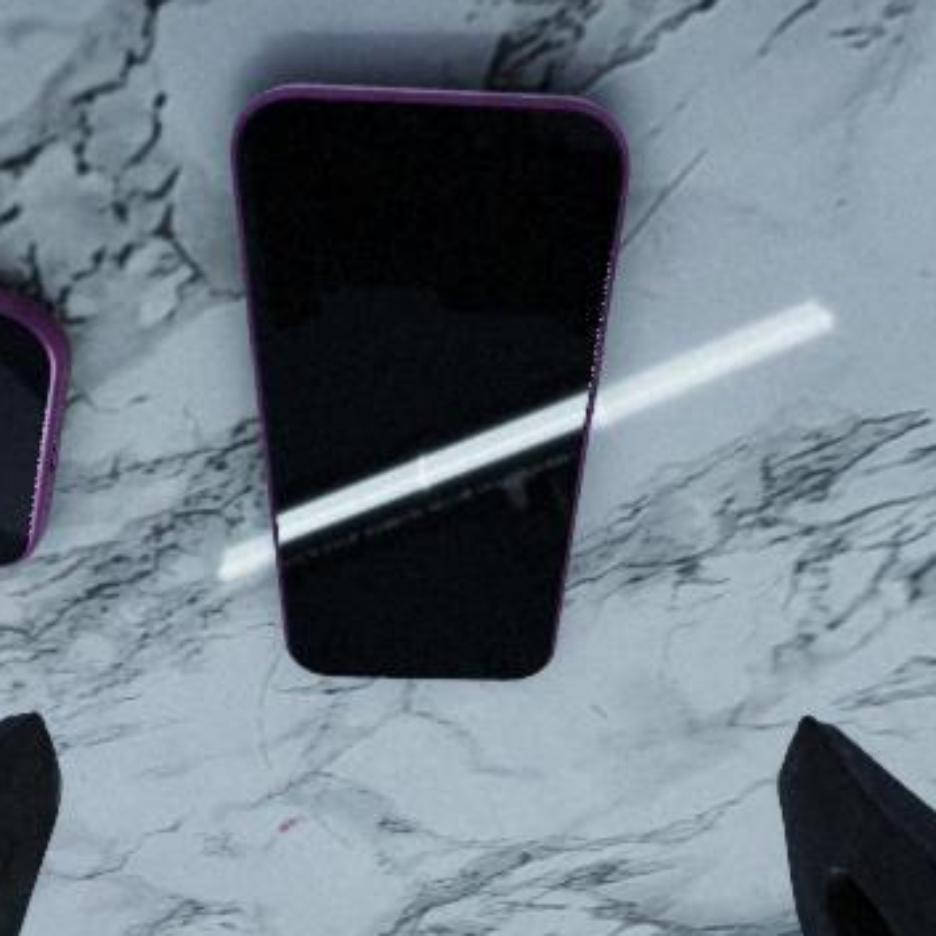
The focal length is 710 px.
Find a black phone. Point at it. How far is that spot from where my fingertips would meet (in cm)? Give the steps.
Where the fingertips would meet: at (417, 755), depth ≈ 9.2 cm
Black phone: at (462, 375), depth ≈ 14.7 cm
Ahead = object depth - fingertip depth = 14.7 - 9.2 = 5.5 cm
Right of the fingertips ≈ 0.6 cm
Down from the fingertips ≈ -5.1 cm
Total distance = √(ahead² + right² + down²) = √(5.5² + 0.6² + (-5.1)²) = 7.5 cm
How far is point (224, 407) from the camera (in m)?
0.16
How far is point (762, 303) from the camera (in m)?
0.15
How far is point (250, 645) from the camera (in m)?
0.20
